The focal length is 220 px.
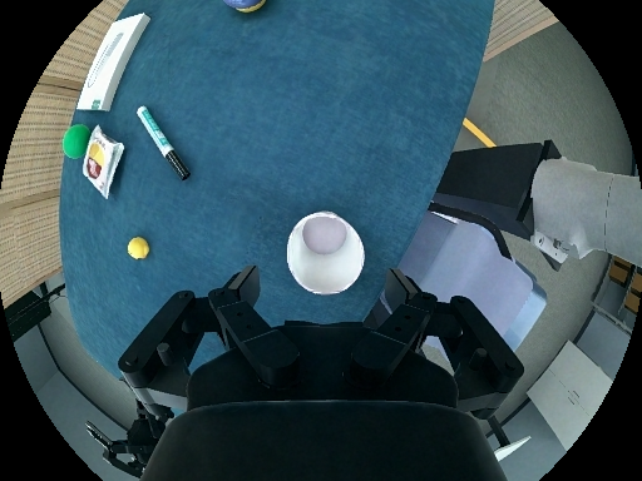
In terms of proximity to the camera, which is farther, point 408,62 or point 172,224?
point 172,224

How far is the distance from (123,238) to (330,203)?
0.346m

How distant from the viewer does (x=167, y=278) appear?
29.0cm

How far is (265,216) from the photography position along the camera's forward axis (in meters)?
0.264

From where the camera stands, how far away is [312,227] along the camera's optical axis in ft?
0.858

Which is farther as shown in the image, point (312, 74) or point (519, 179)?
point (519, 179)

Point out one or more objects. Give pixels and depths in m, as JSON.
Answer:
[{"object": "white flat box", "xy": [107, 108], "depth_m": 0.204}, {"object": "green ball", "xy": [87, 143], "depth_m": 0.206}, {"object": "white paper cup", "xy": [312, 244], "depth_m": 0.267}, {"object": "white snack packet", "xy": [100, 158], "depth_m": 0.211}]

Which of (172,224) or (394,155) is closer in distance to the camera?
(394,155)

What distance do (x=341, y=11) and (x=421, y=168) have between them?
0.804 ft

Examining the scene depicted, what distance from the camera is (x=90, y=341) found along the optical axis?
361 millimetres

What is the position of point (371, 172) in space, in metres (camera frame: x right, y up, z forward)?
(0.059, 0.080, 0.249)

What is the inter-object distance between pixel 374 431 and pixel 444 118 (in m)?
0.313

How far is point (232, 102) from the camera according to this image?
0.737ft

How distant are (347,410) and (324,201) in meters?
0.246

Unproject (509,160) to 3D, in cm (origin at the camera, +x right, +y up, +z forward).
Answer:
(35.8, 15.1, 29.9)

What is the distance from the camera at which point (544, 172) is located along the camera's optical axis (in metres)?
0.212

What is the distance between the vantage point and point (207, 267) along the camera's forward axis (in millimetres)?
283

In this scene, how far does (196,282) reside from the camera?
0.290 metres
